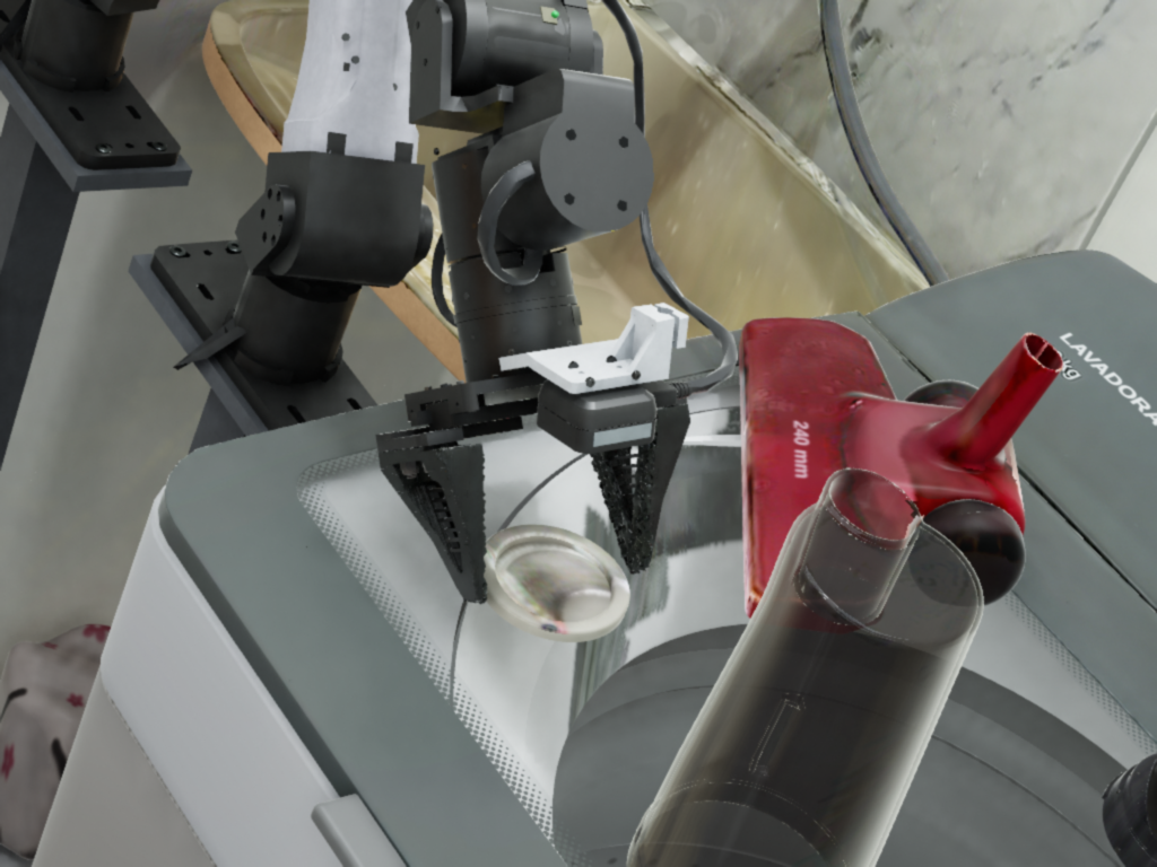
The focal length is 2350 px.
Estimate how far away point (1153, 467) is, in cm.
131.0
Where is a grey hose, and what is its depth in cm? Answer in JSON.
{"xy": [881, 184], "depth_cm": 167.0}
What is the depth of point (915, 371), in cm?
134.1
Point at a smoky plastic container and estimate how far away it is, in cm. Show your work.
Pixel: (886, 589)
Endpoints: (729, 658), (921, 757)
Apparent size = √((921 - 729)² + (757 - 658)²) = 216 px
Physical size ≈ 8.3 cm
Distance from the camera = focal length · physical size / apparent size = 2350 · 8.3 / 216 = 90.3 cm
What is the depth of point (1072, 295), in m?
1.40
